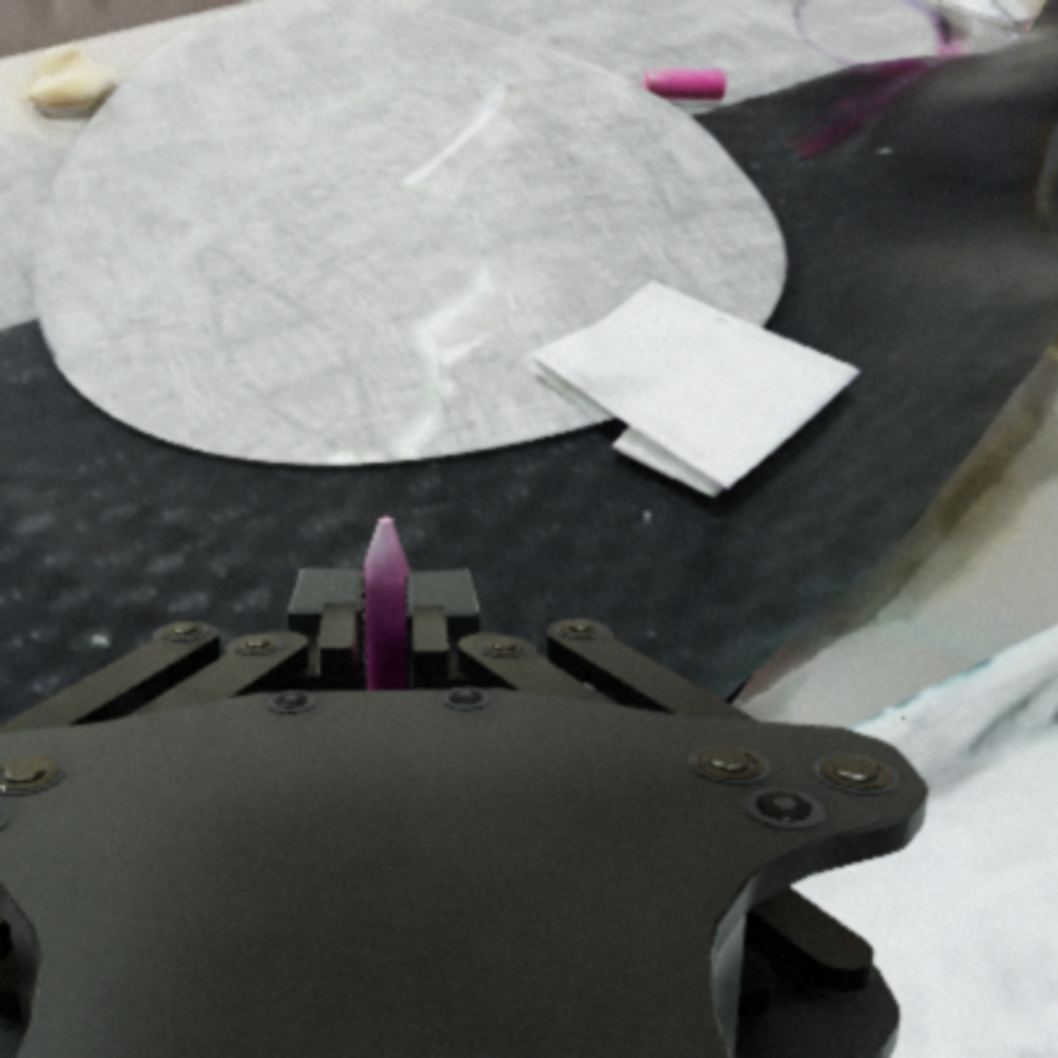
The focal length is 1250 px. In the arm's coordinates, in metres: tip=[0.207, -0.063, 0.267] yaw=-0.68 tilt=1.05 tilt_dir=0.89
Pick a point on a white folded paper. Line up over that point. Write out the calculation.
White folded paper: pixel (667, 345)
Where the gripper would land: below the picture
Gap right in the picture ≈ 0.111 m
Gap up in the picture ≈ 0.280 m
Picture right, in the arm's axes = (cos(yaw), sin(yaw)) = (cos(-0.68), sin(-0.68)) = (0.778, -0.629)
Picture up, in the arm's axes = (-sin(yaw), cos(yaw)) = (0.629, 0.778)
Move = gap right × picture right + gap up × picture up = 0.111 × (0.778, -0.629) + 0.280 × (0.629, 0.778) = (0.262, 0.148) m
New position = tip + move = (0.207, -0.063) + (0.262, 0.148) = (0.469, 0.085) m
Distance to move = √(0.262² + 0.148²) = 0.301 m
Lined up before the move (within 0.02 m)? 0.301 ≥ 0.02, so no
